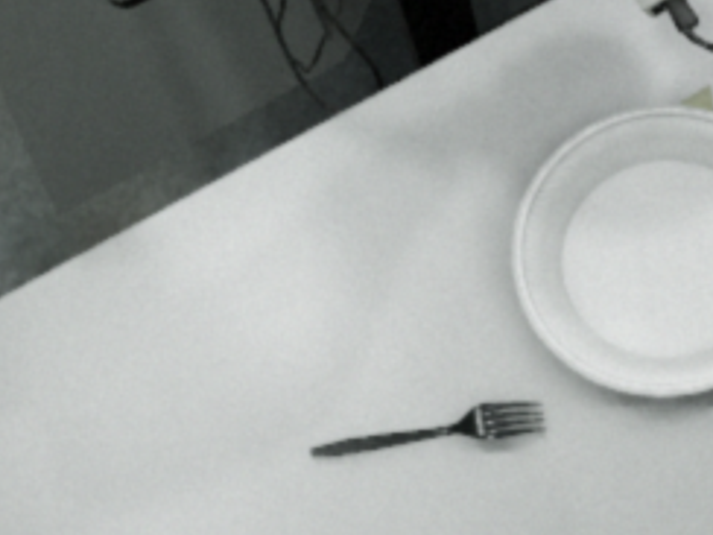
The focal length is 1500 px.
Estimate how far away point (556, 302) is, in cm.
113.5
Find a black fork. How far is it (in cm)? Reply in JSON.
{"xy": [480, 413], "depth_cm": 112.7}
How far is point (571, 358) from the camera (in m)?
1.110
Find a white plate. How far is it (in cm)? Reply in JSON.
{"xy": [603, 255], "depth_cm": 114.7}
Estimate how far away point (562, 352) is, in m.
1.112
